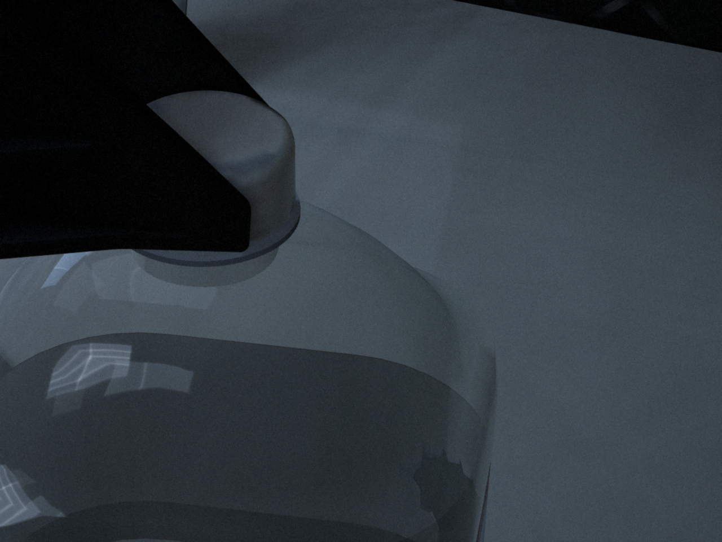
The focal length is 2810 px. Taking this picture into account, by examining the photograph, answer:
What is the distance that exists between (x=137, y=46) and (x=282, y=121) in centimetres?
3.9

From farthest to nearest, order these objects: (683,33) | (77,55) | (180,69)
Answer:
1. (683,33)
2. (180,69)
3. (77,55)

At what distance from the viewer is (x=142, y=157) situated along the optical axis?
612 millimetres

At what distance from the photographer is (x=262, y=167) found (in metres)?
0.625

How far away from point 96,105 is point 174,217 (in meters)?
0.031

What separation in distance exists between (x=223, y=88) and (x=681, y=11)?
1.801 feet

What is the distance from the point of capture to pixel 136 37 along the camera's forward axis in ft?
2.129

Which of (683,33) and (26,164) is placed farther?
(683,33)

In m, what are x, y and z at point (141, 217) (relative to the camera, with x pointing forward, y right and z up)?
(0.620, -0.048, 0.012)

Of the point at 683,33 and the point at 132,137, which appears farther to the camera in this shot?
the point at 683,33

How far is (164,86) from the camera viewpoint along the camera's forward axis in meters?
0.654

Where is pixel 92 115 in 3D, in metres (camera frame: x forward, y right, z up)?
(0.607, -0.058, 0.034)

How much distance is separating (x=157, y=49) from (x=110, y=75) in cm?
4.6

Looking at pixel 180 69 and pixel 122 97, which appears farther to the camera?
pixel 180 69

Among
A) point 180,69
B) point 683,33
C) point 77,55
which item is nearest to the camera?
point 77,55

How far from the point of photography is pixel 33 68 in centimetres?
60.2

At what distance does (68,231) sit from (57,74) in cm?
4.1

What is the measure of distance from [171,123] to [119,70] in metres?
0.024

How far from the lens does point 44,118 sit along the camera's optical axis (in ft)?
1.995

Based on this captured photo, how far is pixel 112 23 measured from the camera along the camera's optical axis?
648 mm

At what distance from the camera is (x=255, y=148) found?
63.1 cm

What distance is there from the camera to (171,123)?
63.9cm

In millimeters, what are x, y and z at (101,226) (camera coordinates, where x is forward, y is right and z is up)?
(621, -57, 10)
